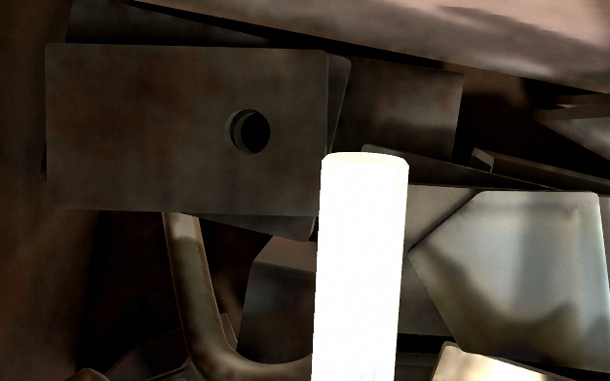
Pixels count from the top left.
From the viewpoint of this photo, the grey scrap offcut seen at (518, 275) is 0.153 m away.
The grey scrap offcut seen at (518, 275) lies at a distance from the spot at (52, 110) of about 0.096 m.
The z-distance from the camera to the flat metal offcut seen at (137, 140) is 0.157 m.
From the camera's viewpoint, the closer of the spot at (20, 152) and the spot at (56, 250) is the spot at (20, 152).
